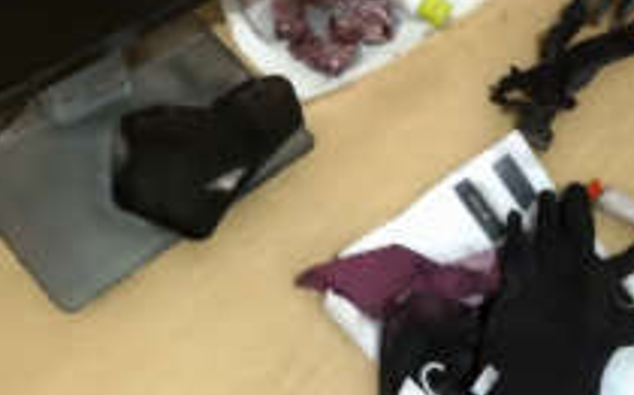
> Let me check the distance from the black glove at (566,284) to the black strap at (581,67). In mm, please. Just the number.
222
> I'm trying to figure out if the black glove at (566,284) or the black strap at (581,67) is closer to the camera. Which?
black glove
> Estimate the distance between the camera and the spot at pixel (155,37). In mm, please. Just the number.
919
> depth of the spot at pixel (499,167)
In mm, please. Just the number.
848
> Find the distance between the spot at pixel (412,134) and the camera. In mm, please. Just the number.
889
> distance camera the spot at pixel (466,236)
In mm, please. Just the number.
831
